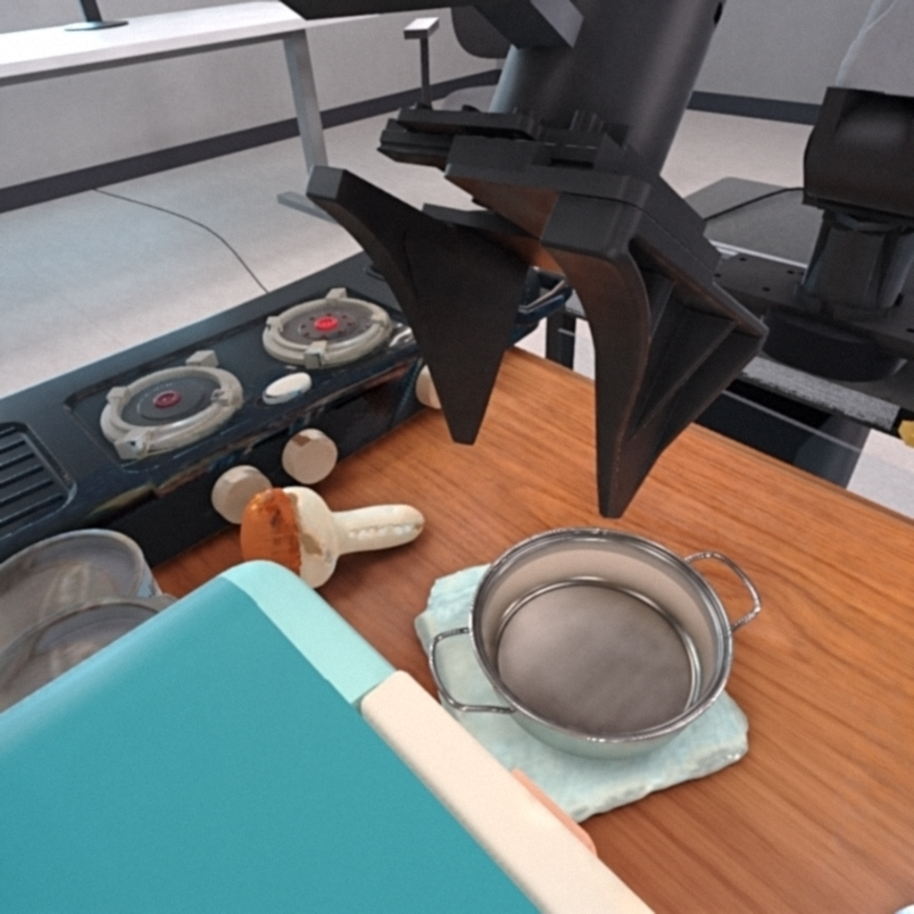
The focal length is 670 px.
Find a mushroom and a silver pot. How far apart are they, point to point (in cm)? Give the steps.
Mushroom: at (270, 527), depth ~ 29.8 cm
Silver pot: at (564, 649), depth ~ 28.1 cm
Offset in the image plane ~ 13.8 cm
Depth offset = 29.8 - 28.1 = 1.7 cm
Total distance = sqrt(offset in the image plane**2 + depth offset**2) = sqrt(13.8**2 + 1.7**2) = 13.9 cm
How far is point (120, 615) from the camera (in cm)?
22.1
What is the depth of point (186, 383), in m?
0.39
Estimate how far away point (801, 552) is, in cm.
32.6
